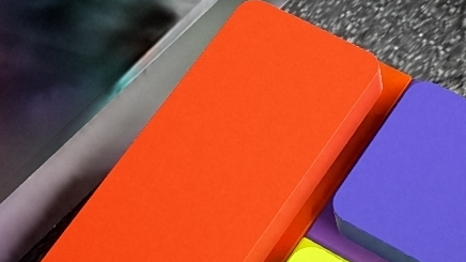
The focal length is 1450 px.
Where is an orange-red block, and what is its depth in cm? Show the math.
Position in the image: (249, 141)
Edges: (133, 142), (290, 255)
Size in pixels = √((290 - 133)² + (255 - 142)²) = 193 px
Actual size ≈ 9.0 cm
Depth = focal length · actual size / size in pixels = 1450 · 9.0 / 193 = 67.6 cm
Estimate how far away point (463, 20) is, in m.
0.860
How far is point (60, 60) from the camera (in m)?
0.776
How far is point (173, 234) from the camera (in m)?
0.644
